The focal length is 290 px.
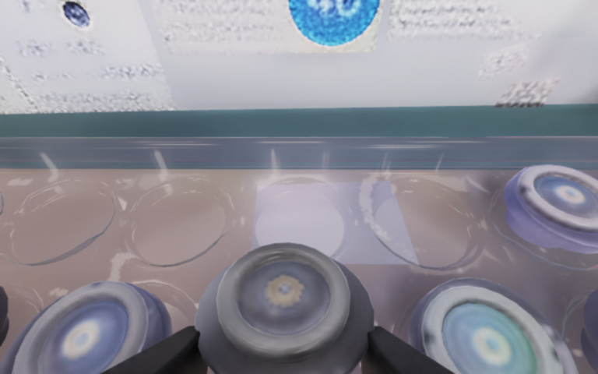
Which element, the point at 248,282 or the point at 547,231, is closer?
the point at 248,282

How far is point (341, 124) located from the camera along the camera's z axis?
0.21m

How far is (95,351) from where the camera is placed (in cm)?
7.0

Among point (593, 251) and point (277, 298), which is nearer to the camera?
point (277, 298)

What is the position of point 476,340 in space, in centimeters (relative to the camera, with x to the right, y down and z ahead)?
(4.3, 3.7, 7.0)

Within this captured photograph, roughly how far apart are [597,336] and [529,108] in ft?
0.64

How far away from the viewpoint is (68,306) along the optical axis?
3.07 inches

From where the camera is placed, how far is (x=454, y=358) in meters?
0.07

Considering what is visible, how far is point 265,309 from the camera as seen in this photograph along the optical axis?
0.202 feet

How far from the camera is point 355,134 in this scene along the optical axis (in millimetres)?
199

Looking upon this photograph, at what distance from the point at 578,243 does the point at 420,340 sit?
0.213 feet

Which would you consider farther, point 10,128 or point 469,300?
point 10,128

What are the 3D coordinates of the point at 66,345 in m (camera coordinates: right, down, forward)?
(-0.057, 0.039, 0.071)

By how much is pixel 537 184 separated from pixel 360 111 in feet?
0.43

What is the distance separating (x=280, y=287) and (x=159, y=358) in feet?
0.09

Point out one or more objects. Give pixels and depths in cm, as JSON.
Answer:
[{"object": "dark round flanged component", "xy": [297, 315], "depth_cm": 6.0}]

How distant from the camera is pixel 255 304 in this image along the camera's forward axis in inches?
2.48

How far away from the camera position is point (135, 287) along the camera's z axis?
0.08 meters
